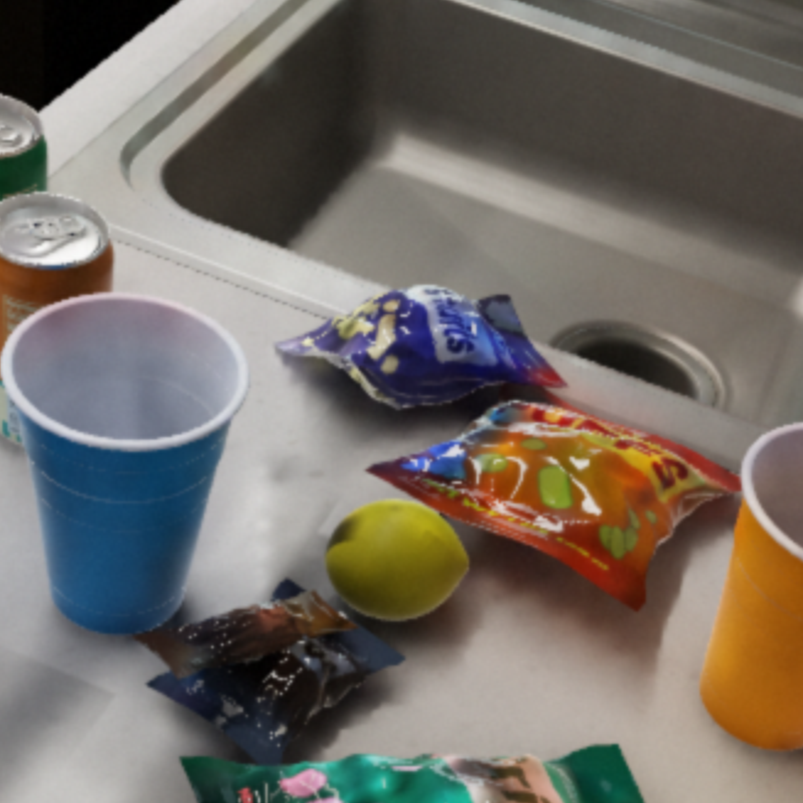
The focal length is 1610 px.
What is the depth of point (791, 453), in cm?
65.1
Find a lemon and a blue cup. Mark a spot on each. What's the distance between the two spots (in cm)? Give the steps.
Lemon: pixel (399, 573), depth ≈ 66.5 cm
Blue cup: pixel (128, 362), depth ≈ 65.1 cm
Gap across the image ≈ 13.9 cm
Depth gap = 66.5 − 65.1 = 1.4 cm
Total distance = √(gap across the image² + depth gap²) = √(13.9² + 1.4²) = 14.0 cm
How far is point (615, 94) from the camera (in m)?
1.139
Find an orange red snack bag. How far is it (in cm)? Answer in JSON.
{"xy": [534, 462], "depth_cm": 72.3}
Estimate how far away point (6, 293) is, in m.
0.676
